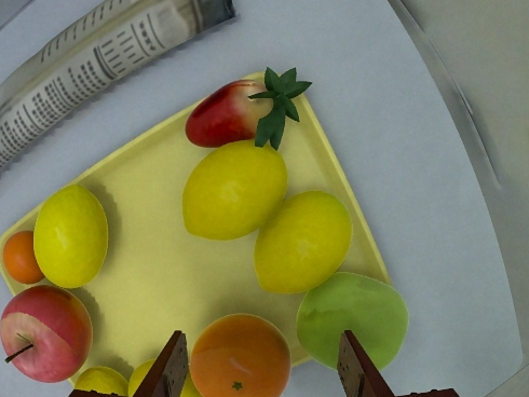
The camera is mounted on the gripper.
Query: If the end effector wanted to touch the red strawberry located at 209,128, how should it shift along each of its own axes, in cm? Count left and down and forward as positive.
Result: (3.4, -11.6, 7.1)
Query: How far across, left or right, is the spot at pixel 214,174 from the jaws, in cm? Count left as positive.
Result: 2.9
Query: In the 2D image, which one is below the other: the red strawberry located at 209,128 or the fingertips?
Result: the fingertips
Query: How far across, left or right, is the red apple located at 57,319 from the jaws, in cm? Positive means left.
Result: 15.3
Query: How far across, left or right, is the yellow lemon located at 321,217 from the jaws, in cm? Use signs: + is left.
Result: -3.5
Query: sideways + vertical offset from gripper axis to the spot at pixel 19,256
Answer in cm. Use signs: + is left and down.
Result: (18.9, -3.1)
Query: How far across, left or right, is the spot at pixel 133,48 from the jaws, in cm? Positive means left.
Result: 9.3
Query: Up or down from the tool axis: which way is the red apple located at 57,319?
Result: down
